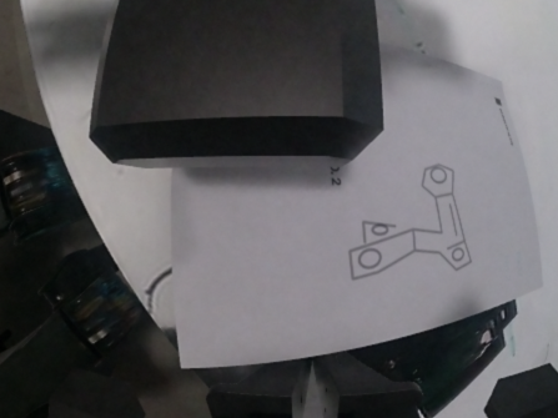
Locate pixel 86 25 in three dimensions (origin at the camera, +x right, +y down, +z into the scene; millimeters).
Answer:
(-106, -95, 123)

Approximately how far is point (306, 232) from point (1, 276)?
1.134m

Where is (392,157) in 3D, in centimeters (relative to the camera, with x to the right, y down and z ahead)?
(5.1, -2.3, 13.2)

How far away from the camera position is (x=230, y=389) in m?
0.088

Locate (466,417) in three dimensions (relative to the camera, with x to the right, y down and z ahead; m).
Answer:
(0.175, 0.208, 0.214)

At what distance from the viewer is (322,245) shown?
0.385ft

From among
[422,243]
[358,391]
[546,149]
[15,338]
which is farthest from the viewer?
[15,338]

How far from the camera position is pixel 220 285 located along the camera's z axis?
4.20 inches

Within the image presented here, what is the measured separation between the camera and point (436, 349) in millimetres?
190

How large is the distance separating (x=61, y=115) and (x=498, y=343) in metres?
0.362

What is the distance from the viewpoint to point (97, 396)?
0.254 feet

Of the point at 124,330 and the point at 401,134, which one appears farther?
the point at 124,330

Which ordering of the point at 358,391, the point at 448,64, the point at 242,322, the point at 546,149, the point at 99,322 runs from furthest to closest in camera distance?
the point at 99,322 → the point at 546,149 → the point at 448,64 → the point at 242,322 → the point at 358,391

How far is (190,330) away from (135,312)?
0.314 metres

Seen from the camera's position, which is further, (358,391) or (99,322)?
(99,322)

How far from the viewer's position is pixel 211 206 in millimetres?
109

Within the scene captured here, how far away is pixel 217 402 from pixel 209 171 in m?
0.081

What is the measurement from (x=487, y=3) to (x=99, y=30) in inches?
11.75

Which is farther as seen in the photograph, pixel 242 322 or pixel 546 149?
pixel 546 149

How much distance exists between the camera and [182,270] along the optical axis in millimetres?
104

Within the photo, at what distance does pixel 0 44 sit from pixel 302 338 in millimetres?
1266

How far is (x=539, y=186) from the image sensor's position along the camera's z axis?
0.690ft

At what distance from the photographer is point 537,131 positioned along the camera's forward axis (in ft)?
0.676
